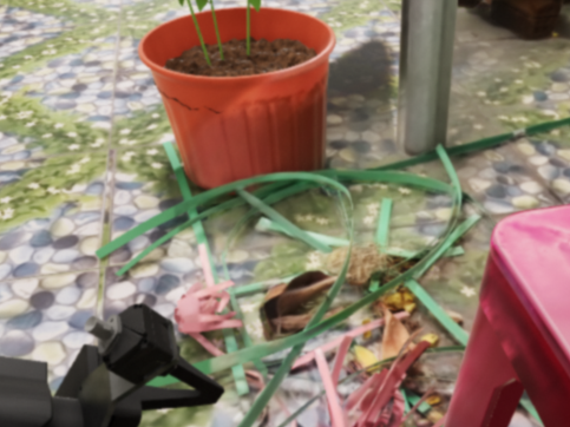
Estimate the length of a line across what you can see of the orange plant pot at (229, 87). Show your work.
Real size: about 34.1 cm
Opposite edges: (138, 47), (329, 58)
Apparent size = sqrt((329 - 138)^2 + (58 - 47)^2) = 191 px
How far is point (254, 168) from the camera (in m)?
1.285
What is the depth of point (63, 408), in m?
0.366
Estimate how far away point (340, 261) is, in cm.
112.8
